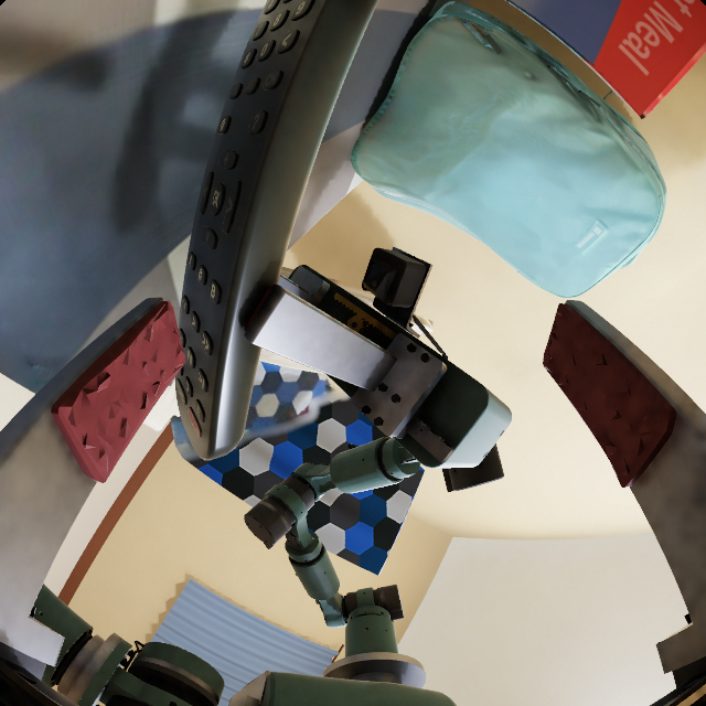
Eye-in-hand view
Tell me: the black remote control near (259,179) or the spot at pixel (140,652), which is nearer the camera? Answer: black remote control near (259,179)
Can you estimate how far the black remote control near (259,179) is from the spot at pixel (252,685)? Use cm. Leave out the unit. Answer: 49.8
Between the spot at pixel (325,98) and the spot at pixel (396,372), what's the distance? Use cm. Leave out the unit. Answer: 10.6
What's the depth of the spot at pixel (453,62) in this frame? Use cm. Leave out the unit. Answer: 26.1
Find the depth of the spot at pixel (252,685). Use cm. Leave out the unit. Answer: 26.2
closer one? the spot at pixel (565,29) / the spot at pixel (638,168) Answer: spot at pixel (565,29)
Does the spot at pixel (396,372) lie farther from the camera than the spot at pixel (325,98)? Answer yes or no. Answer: yes
